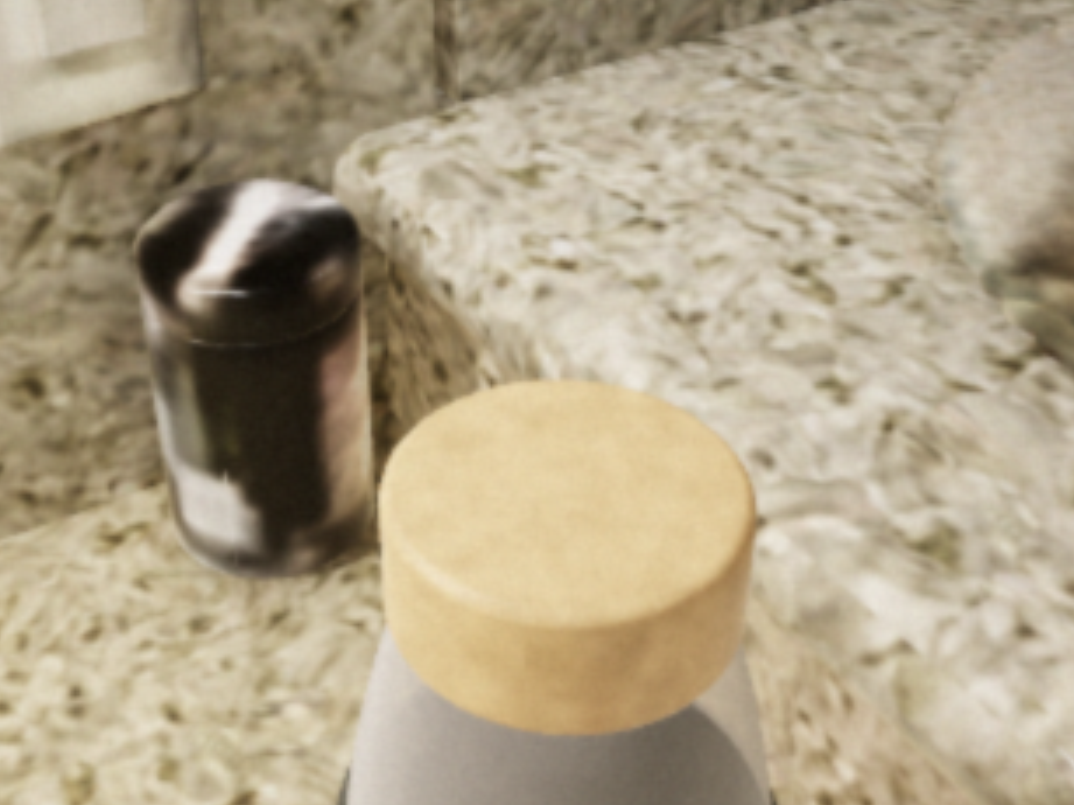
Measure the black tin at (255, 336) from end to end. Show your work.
Actual span: about 13.1 cm
Opposite edges: (241, 182), (277, 580)
Span in the image = sqrt((277 - 241)^2 + (580 - 182)^2) = 400 px
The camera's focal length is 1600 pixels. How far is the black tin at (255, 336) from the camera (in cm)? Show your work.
Distance from the camera = focal length * actual span / span in the image = 1600 * 13.1 / 400 = 52.4 cm
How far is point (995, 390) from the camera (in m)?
0.417
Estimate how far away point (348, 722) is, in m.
0.480
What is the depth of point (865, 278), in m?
0.464
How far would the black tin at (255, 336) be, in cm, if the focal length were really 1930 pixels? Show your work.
Distance from the camera = focal length * actual span / span in the image = 1930 * 13.1 / 400 = 63.2 cm
